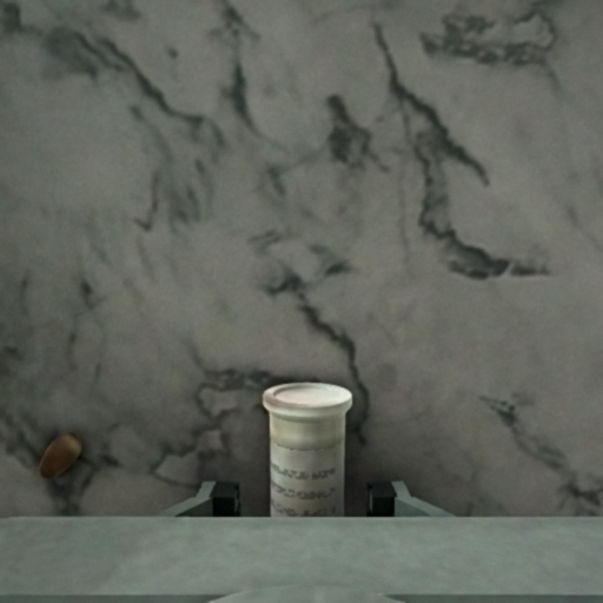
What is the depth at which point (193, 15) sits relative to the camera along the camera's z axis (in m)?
0.196

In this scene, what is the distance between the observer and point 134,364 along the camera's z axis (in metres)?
0.204

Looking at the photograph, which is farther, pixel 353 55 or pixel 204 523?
pixel 353 55

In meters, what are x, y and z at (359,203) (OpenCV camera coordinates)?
(0.024, -0.040, 0.200)

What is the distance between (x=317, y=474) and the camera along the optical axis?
17.5 cm

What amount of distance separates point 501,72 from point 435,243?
0.073 metres

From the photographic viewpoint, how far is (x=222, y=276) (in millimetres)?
202

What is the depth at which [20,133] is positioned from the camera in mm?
199

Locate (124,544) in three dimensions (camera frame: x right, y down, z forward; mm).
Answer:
(-48, 65, 131)

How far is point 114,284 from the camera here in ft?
0.664

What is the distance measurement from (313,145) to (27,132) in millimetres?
117

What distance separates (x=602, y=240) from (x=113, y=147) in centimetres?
20.4

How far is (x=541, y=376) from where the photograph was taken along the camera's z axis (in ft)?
0.668

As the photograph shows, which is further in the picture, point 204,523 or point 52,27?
point 52,27

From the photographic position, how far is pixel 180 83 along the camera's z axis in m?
0.198

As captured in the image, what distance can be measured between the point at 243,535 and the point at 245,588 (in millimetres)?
23
